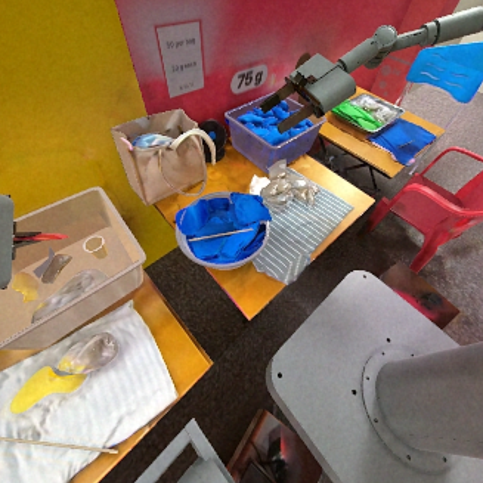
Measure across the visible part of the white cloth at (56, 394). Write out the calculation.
Actual size ~ 24.9 cm
Endpoints: (34, 354), (93, 460)
Size in pixels = sqrt((93 - 34)**2 + (460 - 354)**2) = 121 px
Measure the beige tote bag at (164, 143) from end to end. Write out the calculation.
Actual size ~ 25.2 cm
Endpoints: (154, 113), (181, 193)
Size in pixels = sqrt((181 - 154)**2 + (193 - 113)**2) = 84 px
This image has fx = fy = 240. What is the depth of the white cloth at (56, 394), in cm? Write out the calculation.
Distance = focal length * actual size / size in pixels = 240 * 24.9 / 121 = 49.4 cm
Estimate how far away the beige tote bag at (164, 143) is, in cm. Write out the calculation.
Distance = focal length * actual size / size in pixels = 240 * 25.2 / 84 = 72.0 cm
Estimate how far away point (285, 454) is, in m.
0.691
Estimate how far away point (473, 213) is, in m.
0.874
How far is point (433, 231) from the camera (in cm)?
105.8
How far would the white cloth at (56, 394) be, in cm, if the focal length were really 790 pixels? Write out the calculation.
Distance = focal length * actual size / size in pixels = 790 * 24.9 / 121 = 162.6 cm
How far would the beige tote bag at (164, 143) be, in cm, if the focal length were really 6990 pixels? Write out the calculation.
Distance = focal length * actual size / size in pixels = 6990 * 25.2 / 84 = 2097.0 cm
